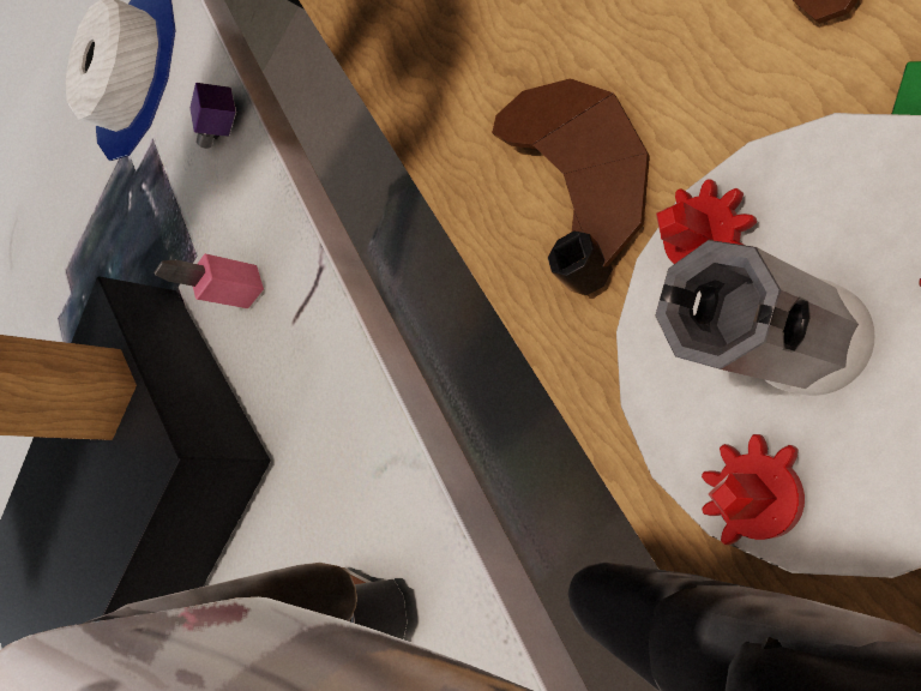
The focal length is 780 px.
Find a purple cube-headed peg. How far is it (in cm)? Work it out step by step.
Position in the image: (206, 121)
Edges: (190, 115), (234, 115)
Size in pixels = 234 - 190 = 44 px
True size ≈ 2.2 cm
Distance = focal length × true size / size in pixels = 780 × 2.2 / 44 = 39.0 cm
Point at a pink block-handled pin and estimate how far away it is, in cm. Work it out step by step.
Position in the image: (240, 282)
Edges: (157, 267), (263, 289)
Size in pixels = √((263 - 157)² + (289 - 267)²) = 108 px
True size ≈ 4.5 cm
Distance = focal length × true size / size in pixels = 780 × 4.5 / 108 = 32.5 cm
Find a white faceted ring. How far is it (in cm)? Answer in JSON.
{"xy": [136, 42], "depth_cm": 44.5}
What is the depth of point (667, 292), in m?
0.184
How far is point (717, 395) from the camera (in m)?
0.236
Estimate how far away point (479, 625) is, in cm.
23.2
